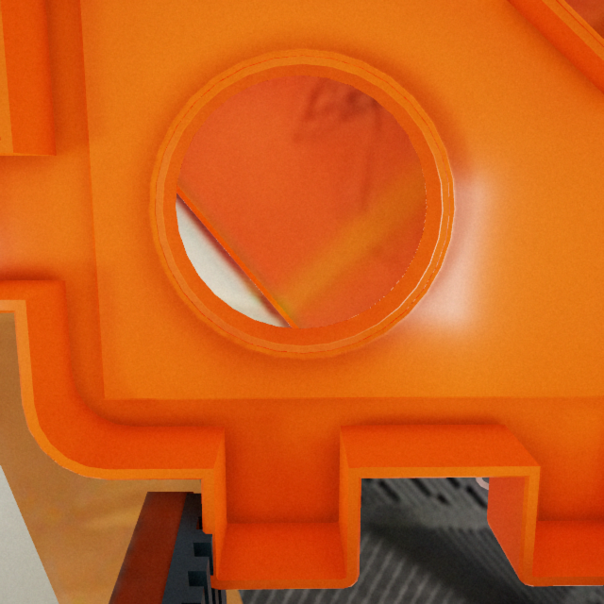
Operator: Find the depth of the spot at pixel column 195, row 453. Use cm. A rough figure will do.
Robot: 8 cm
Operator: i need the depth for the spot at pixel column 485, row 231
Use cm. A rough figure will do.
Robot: 8 cm
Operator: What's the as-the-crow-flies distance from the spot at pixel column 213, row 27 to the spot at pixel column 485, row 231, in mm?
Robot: 40 mm
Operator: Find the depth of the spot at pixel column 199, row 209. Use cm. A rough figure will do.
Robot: 16 cm
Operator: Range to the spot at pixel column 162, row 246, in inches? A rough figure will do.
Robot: 3 in
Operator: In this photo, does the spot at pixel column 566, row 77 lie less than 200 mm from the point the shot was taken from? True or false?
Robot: true
